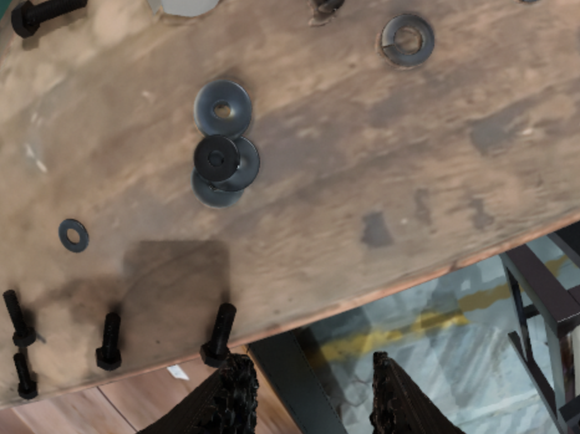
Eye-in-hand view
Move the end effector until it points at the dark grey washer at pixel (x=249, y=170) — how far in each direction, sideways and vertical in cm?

2.5 centimetres left, 3.0 centimetres up.

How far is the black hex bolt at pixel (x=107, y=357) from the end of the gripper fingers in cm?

About 13.7 centimetres.

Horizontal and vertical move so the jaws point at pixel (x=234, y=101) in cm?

2.8 centimetres left, 5.6 centimetres up.

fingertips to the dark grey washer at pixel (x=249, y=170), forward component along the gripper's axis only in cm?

About 7.0 centimetres.

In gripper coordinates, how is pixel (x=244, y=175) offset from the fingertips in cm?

2.7 centimetres left, 2.9 centimetres up, 6.9 centimetres forward.

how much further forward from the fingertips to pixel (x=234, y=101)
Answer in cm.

About 6.9 centimetres.

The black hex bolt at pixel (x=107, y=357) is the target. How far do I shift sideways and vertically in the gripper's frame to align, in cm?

10.7 centimetres left, 5.8 centimetres down.

